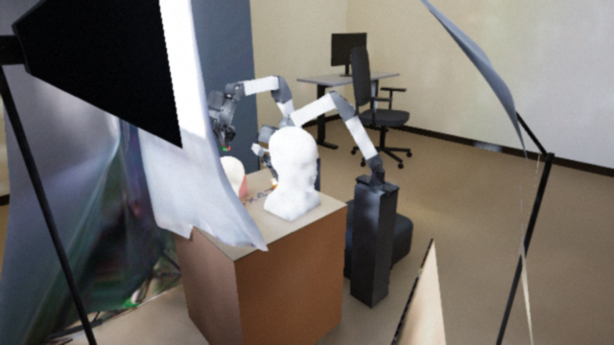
Point (225, 136) is how far from the camera? Use a full sentence.
In camera coordinates, point (225, 136) has a depth of 5.0 feet.
How far is point (313, 199) from me, looking through this camera? Use a full sentence.
From where the picture was taken, point (313, 199) is about 4.4 feet away.
What distance separates point (16, 48) from the camera? Use a full sentence.
Point (16, 48) is at a depth of 2.4 feet.
How far does point (377, 261) lie from the point of view of this shot? Use a full sentence.
The distance from the camera to point (377, 261) is 5.3 feet.
Point (386, 229) or point (283, 187): which one is nearer the camera? Use a full sentence.
The nearer to the camera, of point (386, 229) and point (283, 187), is point (283, 187).
Depth of point (382, 190) from the viewer? Use a full sentence.
Point (382, 190) lies at roughly 4.9 feet from the camera.
Estimate the true distance between point (225, 136) and point (377, 261). Use a full sentence.
The direct distance between point (225, 136) and point (377, 261) works out to 3.0 feet.
